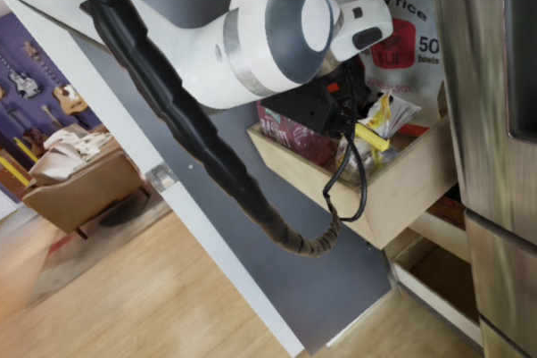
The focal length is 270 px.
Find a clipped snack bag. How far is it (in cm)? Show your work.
Position in the image: (393, 116)
Endpoints: (376, 102), (401, 125)
Apparent size = sqrt((401 - 376)^2 + (125 - 102)^2) = 34 px
Physical size: about 4.7 cm
Depth = focal length * physical size / apparent size = 270 * 4.7 / 34 = 37.3 cm
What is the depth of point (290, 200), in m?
0.730
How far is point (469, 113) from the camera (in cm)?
25.3
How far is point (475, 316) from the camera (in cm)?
81.2
